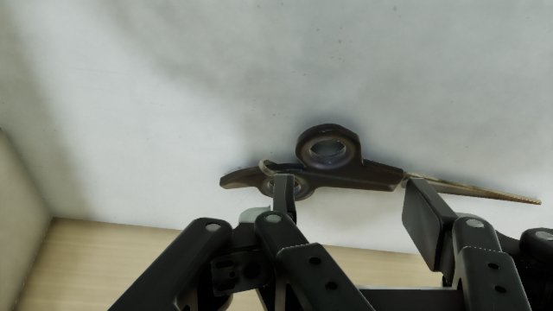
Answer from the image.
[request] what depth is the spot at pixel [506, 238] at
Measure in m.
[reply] 0.126
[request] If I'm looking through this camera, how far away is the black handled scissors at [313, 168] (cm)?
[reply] 18.7
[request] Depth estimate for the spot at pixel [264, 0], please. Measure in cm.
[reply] 12.8
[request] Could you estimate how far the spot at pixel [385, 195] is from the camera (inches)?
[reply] 8.6
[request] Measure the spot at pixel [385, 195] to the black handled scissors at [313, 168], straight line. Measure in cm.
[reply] 5.6
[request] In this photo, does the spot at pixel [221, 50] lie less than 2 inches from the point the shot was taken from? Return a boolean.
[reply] False
